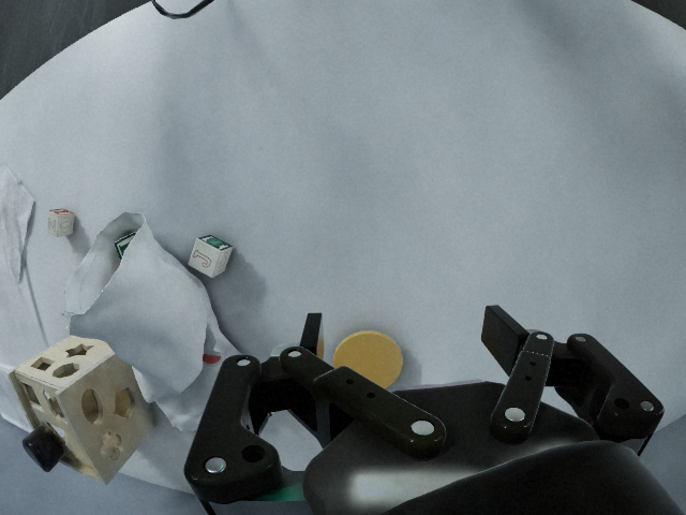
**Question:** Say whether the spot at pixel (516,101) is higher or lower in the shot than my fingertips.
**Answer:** higher

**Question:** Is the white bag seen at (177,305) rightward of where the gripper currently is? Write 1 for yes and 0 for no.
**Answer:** 0

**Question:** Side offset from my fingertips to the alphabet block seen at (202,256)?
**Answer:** left by 0.170 m

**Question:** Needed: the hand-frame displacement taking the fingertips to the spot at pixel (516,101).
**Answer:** right by 0.148 m; up by 0.166 m; forward by 0.145 m

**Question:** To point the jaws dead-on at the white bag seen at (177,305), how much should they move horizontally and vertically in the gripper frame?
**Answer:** left by 0.179 m; down by 0.029 m

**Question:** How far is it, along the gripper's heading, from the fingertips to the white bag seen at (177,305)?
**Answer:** approximately 0.078 m

